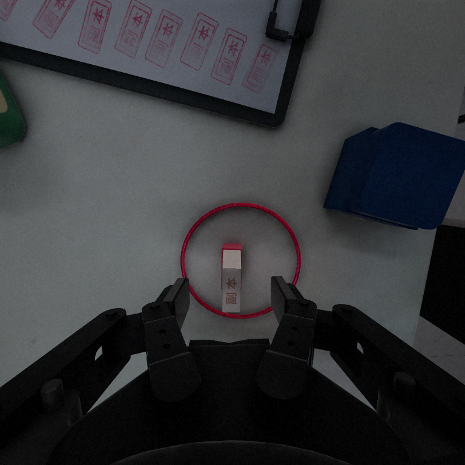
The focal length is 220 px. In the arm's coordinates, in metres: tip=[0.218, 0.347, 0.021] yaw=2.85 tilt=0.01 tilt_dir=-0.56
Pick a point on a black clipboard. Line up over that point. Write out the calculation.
Black clipboard: pixel (94, 75)
Going straight down, the gripper lands at: (230, 270)
Offset right in the image ≈ -0.109 m
Offset up in the image ≈ 0.165 m
Image right, in the arm's axes = (cos(yaw), sin(yaw)) = (cos(2.85), sin(2.85)) = (-0.958, 0.287)
Image up, in the arm's axes = (-sin(yaw), cos(yaw)) = (-0.287, -0.958)
Move = offset right × image right + offset up × image up = -0.109 × (-0.958, 0.287) + 0.165 × (-0.287, -0.958) = (0.057, -0.189) m
Target = tip + move = (0.218, 0.347) + (0.057, -0.189) = (0.275, 0.158) m
Distance to move = √(0.057² + (-0.189)²) = 0.197 m
Lined up already (within 0.02 m)? 0.197 ≥ 0.02, so no
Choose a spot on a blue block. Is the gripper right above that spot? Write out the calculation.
Blue block: pixel (382, 186)
Going straight down, the gripper lands at: (230, 270)
Offset right in the image ≈ 0.103 m
Offset up in the image ≈ 0.070 m
Image right, in the arm's axes = (cos(yaw), sin(yaw)) = (cos(2.85), sin(2.85)) = (-0.958, 0.287)
Image up, in the arm's axes = (-sin(yaw), cos(yaw)) = (-0.287, -0.958)
Move = offset right × image right + offset up × image up = 0.103 × (-0.958, 0.287) + 0.070 × (-0.287, -0.958) = (-0.119, -0.037) m
Target = tip + move = (0.218, 0.347) + (-0.119, -0.037) = (0.099, 0.310) m
Distance to move = √((-0.119)² + (-0.037)²) = 0.125 m
Lined up (within 0.02 m)? 0.125 ≥ 0.02, so no
